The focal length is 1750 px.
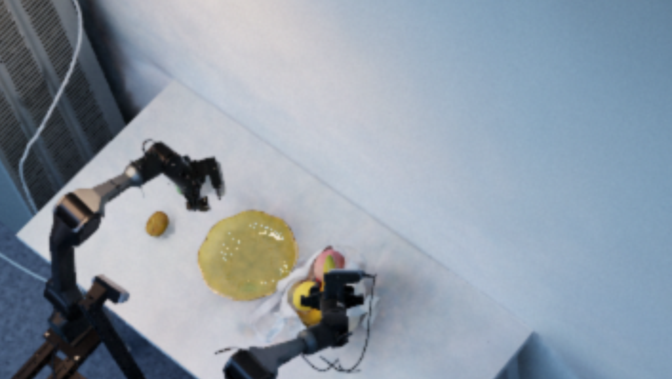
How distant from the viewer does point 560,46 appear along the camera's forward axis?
2954 millimetres

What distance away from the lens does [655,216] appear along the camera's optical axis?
319.7 centimetres

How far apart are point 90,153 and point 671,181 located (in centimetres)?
230.3

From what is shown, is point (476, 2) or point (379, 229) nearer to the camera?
point (476, 2)

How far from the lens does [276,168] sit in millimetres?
4434

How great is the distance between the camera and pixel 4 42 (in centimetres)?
438.4

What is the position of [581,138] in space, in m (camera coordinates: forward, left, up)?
(3.166, -0.445, 0.093)

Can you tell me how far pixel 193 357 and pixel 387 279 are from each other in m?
0.505

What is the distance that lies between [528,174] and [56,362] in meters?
1.421

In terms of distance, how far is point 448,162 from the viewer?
3.712 metres

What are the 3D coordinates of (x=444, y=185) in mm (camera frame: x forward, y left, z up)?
(3830, -238, 8)

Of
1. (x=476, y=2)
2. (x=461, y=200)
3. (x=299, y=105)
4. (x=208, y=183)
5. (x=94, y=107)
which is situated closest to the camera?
(x=476, y=2)

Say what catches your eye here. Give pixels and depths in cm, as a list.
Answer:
- white cloth bag (358, 258): 414.2 cm
- amber glass plate (248, 242): 433.8 cm

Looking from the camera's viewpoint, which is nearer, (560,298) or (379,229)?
(560,298)

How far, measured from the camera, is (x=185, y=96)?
4573 millimetres

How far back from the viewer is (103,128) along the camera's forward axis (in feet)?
16.286

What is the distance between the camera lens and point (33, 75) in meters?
4.555

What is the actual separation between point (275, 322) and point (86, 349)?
482 mm
